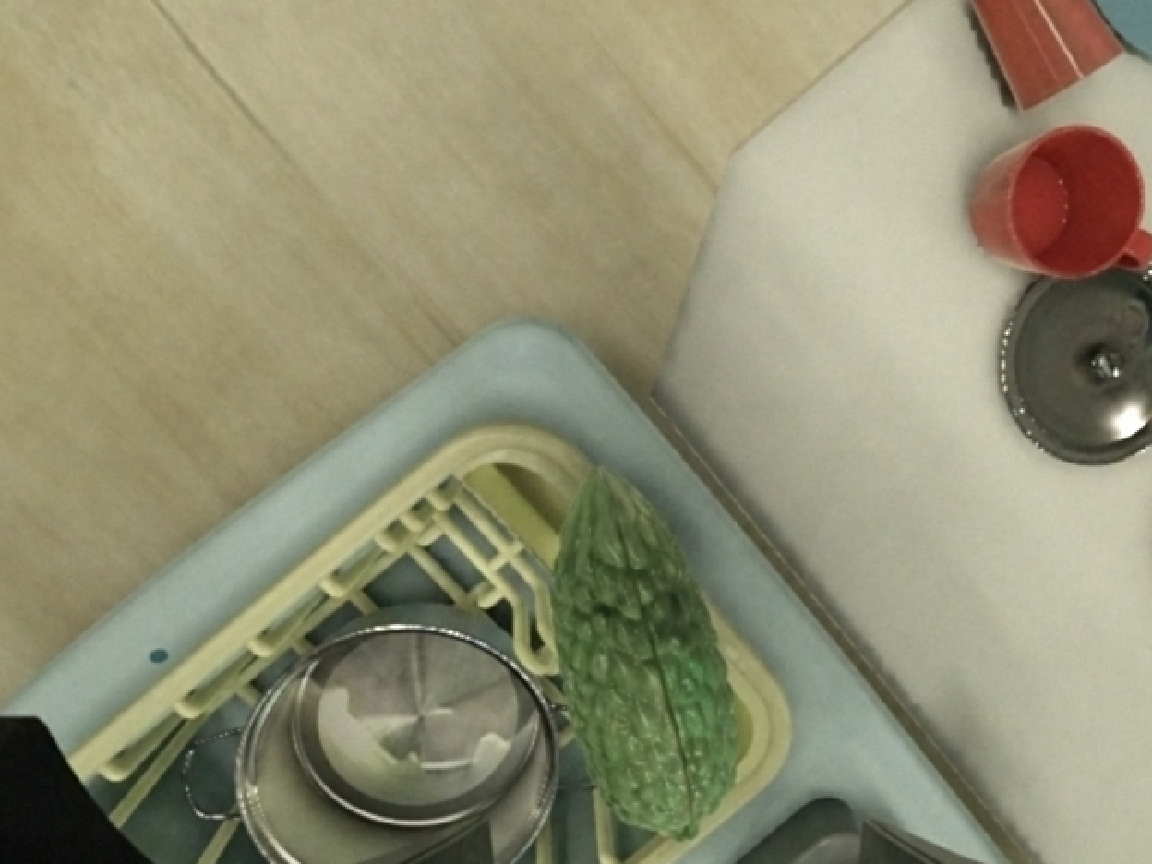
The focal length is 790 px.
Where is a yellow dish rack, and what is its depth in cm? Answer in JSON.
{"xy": [508, 471], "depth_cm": 26.1}
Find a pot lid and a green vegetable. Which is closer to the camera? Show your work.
Pot lid: at (1073, 364), depth ≈ 35.0 cm
Green vegetable: at (674, 732), depth ≈ 18.9 cm
Compare the depths: 18.9 < 35.0
Closer: green vegetable
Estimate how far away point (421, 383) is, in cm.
22.3
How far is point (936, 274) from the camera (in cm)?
33.9
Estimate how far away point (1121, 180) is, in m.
0.31
